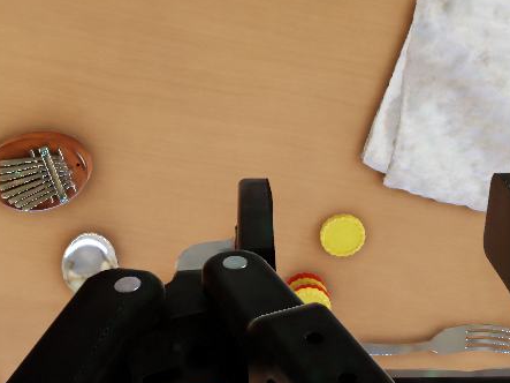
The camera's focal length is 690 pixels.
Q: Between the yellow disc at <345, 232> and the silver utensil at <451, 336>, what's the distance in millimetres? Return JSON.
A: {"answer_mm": 127}
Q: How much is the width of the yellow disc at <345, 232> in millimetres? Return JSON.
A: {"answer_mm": 33}
